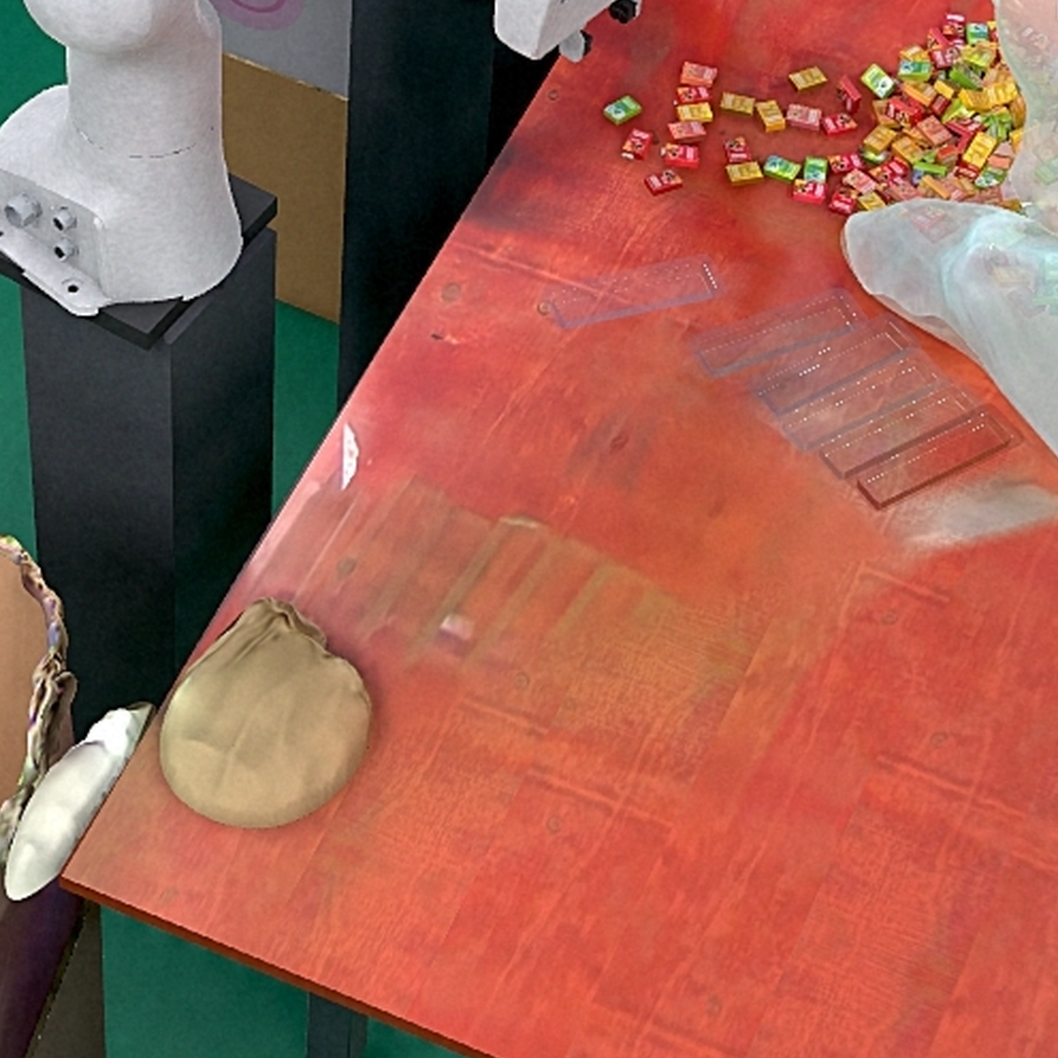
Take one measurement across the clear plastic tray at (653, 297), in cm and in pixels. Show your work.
Physical size ≈ 13.8 cm
Edge pixels: (546, 309), (720, 273)
Size in pixels = sqrt((720 - 546)^2 + (309 - 273)^2) = 178 px
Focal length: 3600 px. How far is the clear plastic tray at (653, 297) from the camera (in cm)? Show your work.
Depth = focal length * physical size / size in pixels = 3600 * 13.8 / 178 = 279.1 cm
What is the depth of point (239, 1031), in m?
3.08
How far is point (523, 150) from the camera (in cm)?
279.8
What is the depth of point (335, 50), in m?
3.32
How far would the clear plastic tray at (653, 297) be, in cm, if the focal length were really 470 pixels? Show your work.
Depth = focal length * physical size / size in pixels = 470 * 13.8 / 178 = 36.4 cm
